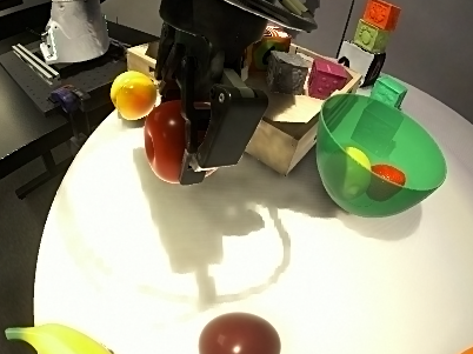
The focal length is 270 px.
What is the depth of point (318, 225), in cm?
24.1
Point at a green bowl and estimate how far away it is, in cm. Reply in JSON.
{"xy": [353, 192], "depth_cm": 20.9}
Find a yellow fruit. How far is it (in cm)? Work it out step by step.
Pixel: (133, 106)
Opposite edges: (117, 110), (149, 78)
Apparent span = √((149 − 117)² + (110 − 78)²) = 45 px
True span ≈ 5.5 cm
Depth = focal length × true span ÷ apparent span = 270 × 5.5 ÷ 45 = 33.0 cm
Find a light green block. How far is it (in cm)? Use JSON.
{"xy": [372, 33], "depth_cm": 44.7}
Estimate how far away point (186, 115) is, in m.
0.18
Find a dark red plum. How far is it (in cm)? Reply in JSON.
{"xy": [221, 349], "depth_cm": 11.5}
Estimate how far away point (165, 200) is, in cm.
24.9
